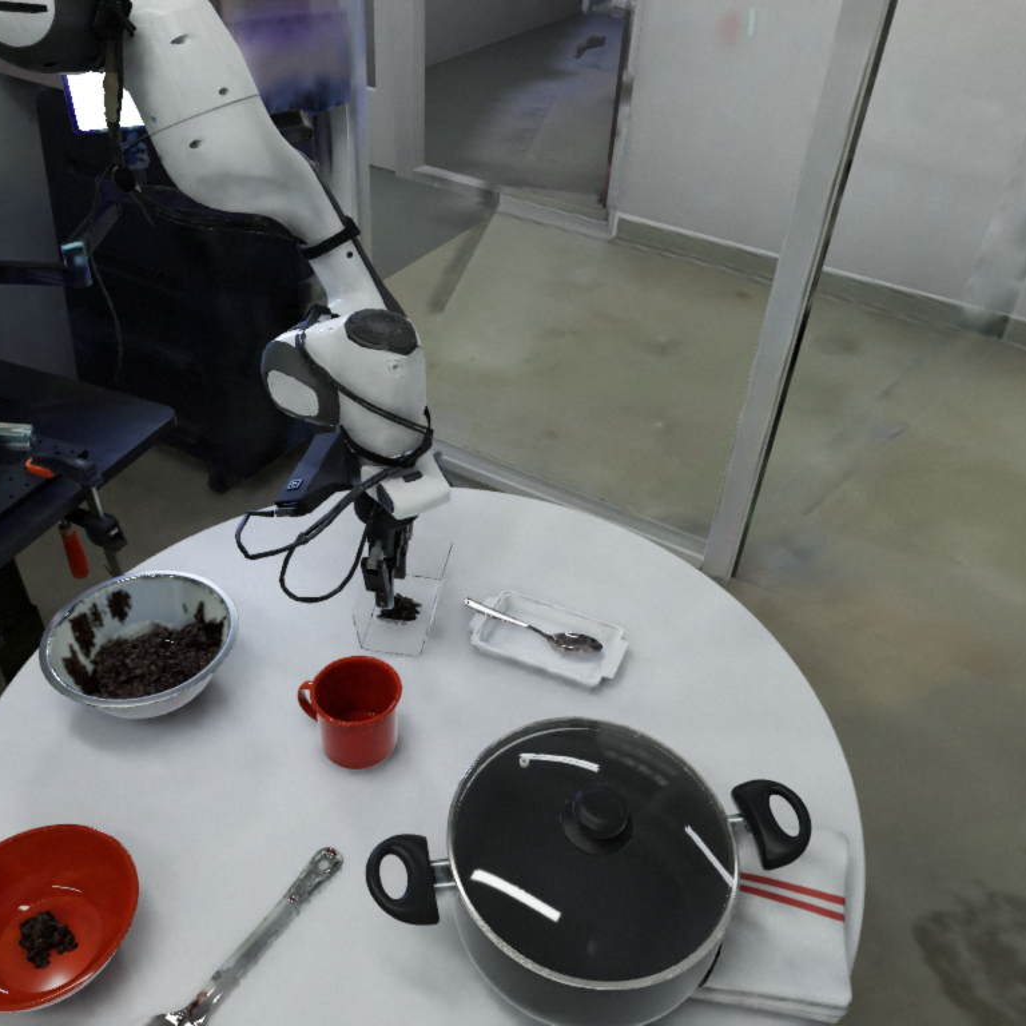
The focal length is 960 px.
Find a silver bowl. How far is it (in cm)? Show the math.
Pixel: (75, 627)
Edge pixels: (40, 644), (233, 644)
Size in pixels = 233 − 40 = 193 px
Physical size ≈ 19.7 cm
Depth = focal length × physical size / size in pixels = 960 × 19.7 / 193 = 98.0 cm
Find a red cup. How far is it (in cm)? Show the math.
Pixel: (377, 688)
Edge pixels: (334, 661), (383, 759)
Size in pixels = √((383 − 334)² + (759 − 661)²) = 110 px
Physical size ≈ 11.3 cm
Depth = focal length × physical size / size in pixels = 960 × 11.3 / 110 = 98.6 cm
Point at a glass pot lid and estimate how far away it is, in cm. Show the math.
Pixel: (532, 832)
Edge pixels: (486, 746), (697, 957)
Size in pixels = √((697 − 486)² + (957 − 746)²) = 298 px
Physical size ≈ 24.3 cm
Depth = focal length × physical size / size in pixels = 960 × 24.3 / 298 = 78.3 cm
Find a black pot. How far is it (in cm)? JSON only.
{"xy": [772, 854], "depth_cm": 81.8}
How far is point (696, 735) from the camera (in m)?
1.045
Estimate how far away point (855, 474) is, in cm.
273.1
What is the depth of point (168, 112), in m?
0.857
